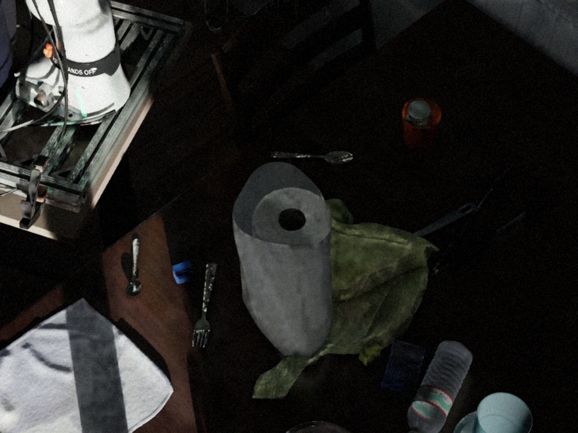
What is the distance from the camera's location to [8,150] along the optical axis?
2.337 meters

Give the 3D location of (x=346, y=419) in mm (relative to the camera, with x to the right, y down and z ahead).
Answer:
(97, 343, 2032)

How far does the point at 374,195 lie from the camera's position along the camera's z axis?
2.303 meters

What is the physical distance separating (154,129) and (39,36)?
0.933 meters

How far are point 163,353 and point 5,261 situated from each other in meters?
1.000

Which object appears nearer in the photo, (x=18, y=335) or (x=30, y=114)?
(x=18, y=335)

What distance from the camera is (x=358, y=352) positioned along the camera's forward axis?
6.878 feet

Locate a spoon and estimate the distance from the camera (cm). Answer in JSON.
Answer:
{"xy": [336, 158], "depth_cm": 235.1}

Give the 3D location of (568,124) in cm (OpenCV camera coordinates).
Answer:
(55.9, -18.4, 240.9)

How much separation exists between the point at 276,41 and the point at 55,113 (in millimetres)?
453

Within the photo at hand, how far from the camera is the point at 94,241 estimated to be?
10.317 feet

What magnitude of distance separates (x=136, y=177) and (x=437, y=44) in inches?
41.86

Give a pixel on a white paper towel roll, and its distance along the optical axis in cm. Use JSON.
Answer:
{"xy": [287, 275], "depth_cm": 191.9}

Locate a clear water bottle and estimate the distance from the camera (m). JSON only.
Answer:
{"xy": [446, 370], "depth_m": 2.015}

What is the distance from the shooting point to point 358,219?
89.38 inches

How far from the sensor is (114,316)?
7.038 ft

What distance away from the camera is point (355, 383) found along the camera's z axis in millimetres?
2071

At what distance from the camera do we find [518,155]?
92.96 inches

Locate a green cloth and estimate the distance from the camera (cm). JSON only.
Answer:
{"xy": [358, 295], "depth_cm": 212.8}

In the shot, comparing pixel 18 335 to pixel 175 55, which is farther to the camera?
pixel 175 55

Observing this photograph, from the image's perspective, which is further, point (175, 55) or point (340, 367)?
point (175, 55)
